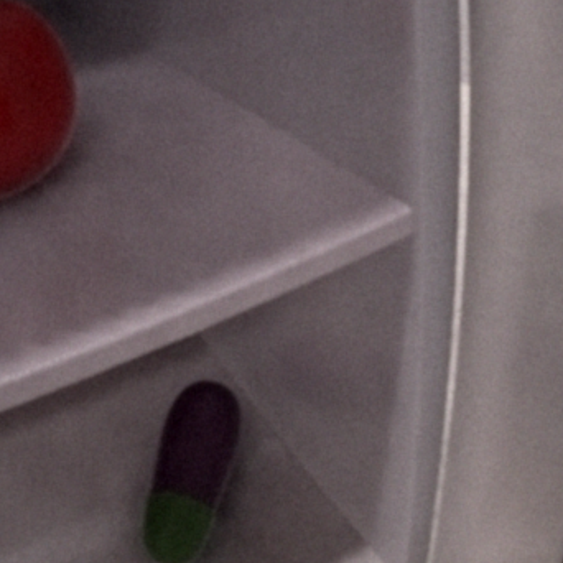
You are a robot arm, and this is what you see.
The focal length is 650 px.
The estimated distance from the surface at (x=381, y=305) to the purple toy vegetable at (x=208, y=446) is 0.111 metres.
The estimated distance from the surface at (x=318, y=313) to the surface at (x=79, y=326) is 0.086 metres.
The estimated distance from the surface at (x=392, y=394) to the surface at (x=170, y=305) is 0.073 metres.
